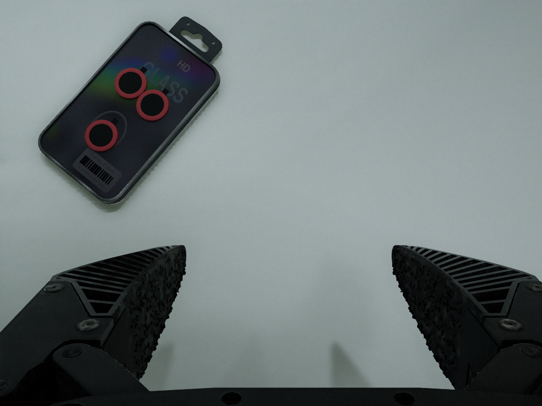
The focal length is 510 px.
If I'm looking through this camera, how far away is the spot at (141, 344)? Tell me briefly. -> Roughly 6 inches.
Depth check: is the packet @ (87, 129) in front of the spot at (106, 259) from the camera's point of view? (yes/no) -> no
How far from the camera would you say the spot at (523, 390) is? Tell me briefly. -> Estimated at 4 inches.
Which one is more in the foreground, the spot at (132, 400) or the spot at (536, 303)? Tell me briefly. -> The spot at (132, 400) is closer.
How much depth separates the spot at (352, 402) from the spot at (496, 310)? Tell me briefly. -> Approximately 2 inches.
